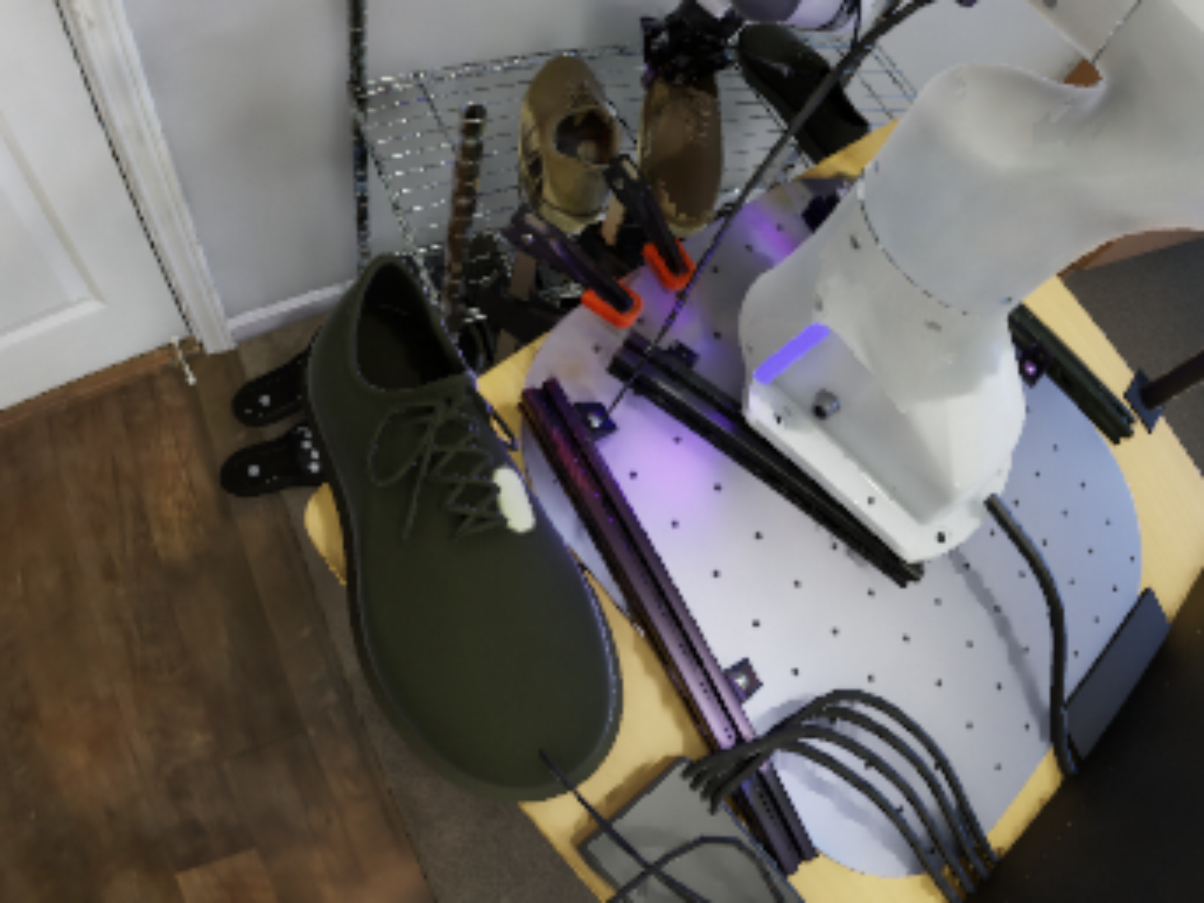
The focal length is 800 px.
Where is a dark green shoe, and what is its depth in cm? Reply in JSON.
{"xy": [432, 512], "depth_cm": 39.7}
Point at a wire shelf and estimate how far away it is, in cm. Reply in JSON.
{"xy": [470, 159], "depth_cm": 59.1}
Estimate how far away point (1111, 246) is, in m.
1.546
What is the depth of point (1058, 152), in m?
0.238
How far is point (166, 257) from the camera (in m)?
1.113
